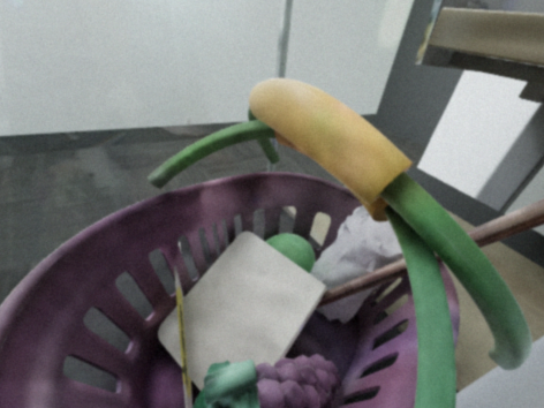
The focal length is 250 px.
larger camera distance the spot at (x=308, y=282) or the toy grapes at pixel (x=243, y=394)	The spot at (x=308, y=282)
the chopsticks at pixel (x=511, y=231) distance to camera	124 millimeters
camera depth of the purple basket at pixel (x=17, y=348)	96 millimeters
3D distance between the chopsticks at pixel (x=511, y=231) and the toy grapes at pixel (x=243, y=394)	157 millimeters
